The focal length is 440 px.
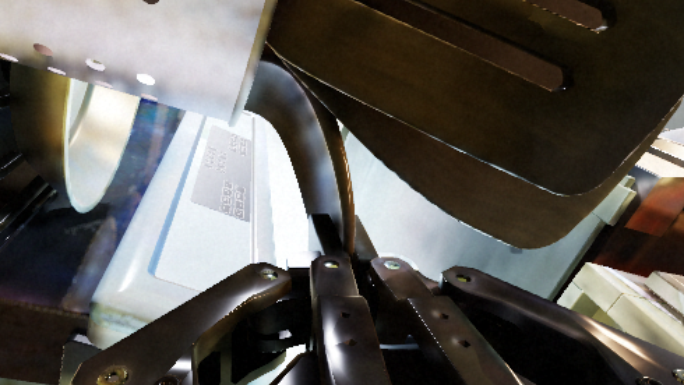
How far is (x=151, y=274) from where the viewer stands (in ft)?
1.227

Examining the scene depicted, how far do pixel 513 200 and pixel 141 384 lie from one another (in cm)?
11.6

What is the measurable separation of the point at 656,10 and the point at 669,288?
1.019 feet

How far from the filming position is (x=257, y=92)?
176mm

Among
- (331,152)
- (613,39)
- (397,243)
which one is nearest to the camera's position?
(613,39)

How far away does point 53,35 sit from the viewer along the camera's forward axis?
0.114 metres

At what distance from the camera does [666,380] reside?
96 millimetres

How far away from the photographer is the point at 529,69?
13.2 cm

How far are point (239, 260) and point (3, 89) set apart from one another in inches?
10.51

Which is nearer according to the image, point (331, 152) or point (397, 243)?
point (331, 152)

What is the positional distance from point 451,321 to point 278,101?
11.5cm

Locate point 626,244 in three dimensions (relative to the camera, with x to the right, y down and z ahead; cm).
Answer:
(22.1, 4.2, 38.8)

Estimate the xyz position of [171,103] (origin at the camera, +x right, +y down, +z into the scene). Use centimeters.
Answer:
(-6.0, -3.1, 14.7)

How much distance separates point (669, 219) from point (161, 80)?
391 millimetres

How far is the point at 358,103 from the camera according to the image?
12.9cm

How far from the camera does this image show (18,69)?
0.906 ft

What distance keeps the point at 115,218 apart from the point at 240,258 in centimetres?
14.4

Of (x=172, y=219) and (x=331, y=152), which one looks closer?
(x=331, y=152)

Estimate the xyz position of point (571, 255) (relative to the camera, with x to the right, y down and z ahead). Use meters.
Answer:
(0.187, 0.054, 0.402)

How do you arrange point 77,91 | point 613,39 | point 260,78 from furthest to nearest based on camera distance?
point 77,91
point 260,78
point 613,39

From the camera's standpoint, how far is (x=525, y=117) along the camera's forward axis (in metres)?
0.106

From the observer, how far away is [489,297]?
0.387 feet

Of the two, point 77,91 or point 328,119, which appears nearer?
point 328,119
